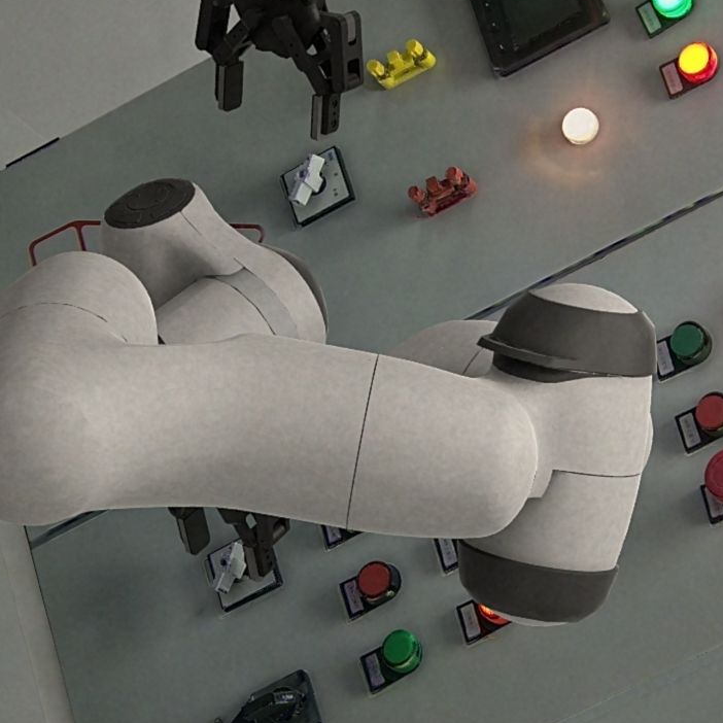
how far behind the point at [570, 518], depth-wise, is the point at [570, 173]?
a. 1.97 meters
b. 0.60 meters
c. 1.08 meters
b.
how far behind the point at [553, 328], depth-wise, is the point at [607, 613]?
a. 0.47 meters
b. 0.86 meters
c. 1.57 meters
a.
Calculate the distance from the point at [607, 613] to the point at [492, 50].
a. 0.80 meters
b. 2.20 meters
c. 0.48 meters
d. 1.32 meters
c.
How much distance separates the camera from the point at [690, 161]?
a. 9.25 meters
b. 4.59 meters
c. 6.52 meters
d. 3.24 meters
d.
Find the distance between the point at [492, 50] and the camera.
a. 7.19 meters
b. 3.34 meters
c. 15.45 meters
b.
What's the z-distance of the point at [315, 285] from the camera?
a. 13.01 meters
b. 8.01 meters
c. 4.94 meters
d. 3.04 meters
d.
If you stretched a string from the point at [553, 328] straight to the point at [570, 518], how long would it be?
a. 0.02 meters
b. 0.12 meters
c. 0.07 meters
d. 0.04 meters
b.
